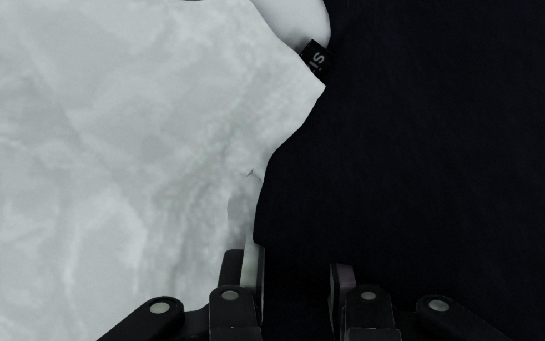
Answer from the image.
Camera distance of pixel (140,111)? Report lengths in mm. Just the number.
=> 196
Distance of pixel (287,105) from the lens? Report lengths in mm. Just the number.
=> 193
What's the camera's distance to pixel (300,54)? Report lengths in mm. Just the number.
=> 198
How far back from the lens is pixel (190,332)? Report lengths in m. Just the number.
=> 0.15
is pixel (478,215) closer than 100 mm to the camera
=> No
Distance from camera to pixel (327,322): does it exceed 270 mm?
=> No
